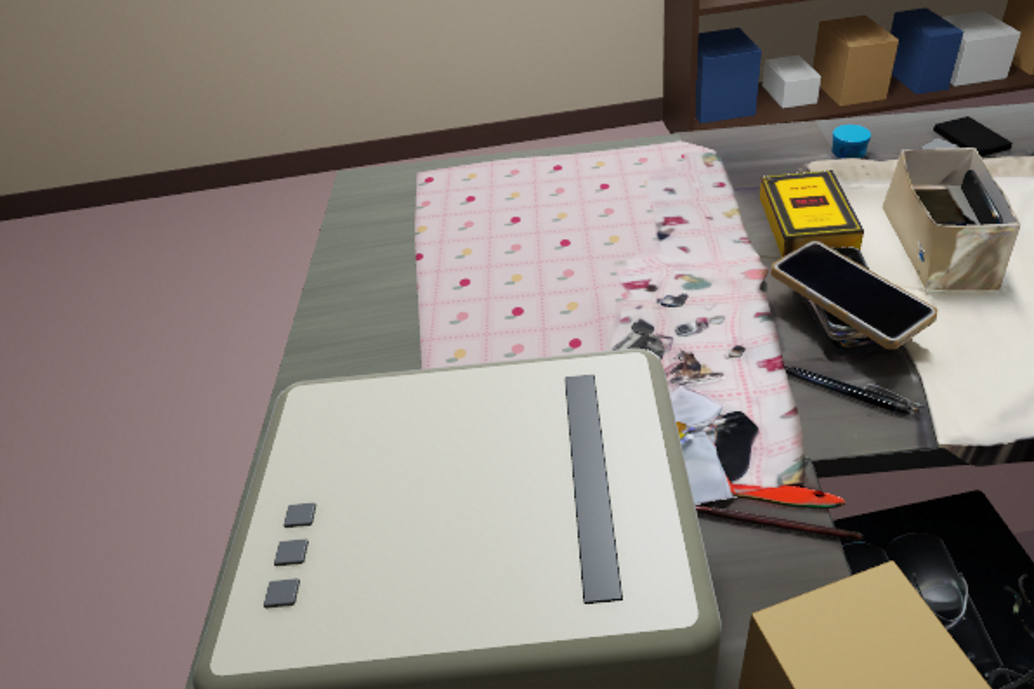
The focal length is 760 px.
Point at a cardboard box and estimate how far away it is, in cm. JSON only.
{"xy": [965, 245], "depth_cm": 89.6}
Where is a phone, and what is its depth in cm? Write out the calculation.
Location: (871, 314)
Edge pixels: (786, 256), (919, 332)
Size in pixels = sqrt((919 - 786)**2 + (332 - 256)**2) = 153 px
Real size ~ 17.9 cm
Depth = focal length * real size / size in pixels = 760 * 17.9 / 153 = 88.9 cm
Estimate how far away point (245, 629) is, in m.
0.482
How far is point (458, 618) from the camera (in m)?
0.478
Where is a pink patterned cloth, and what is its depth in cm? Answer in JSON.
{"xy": [611, 261], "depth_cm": 102.4}
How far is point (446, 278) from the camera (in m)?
1.015
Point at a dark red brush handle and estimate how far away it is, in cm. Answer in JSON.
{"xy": [830, 531], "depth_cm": 69.1}
